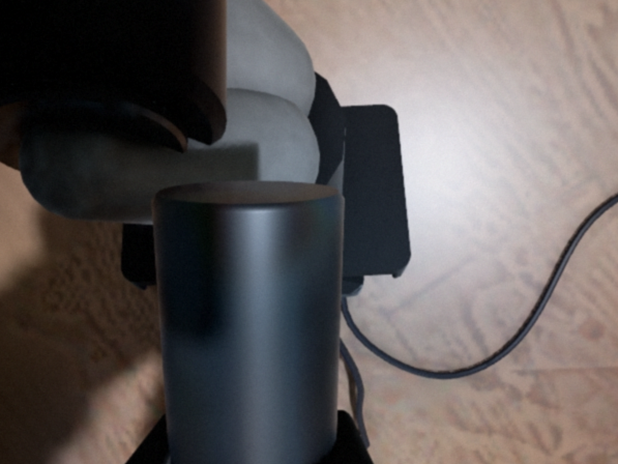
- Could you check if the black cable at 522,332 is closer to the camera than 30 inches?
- yes
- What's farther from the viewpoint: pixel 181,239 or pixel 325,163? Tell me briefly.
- Pixel 325,163, I'd say.
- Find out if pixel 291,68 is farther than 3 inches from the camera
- yes
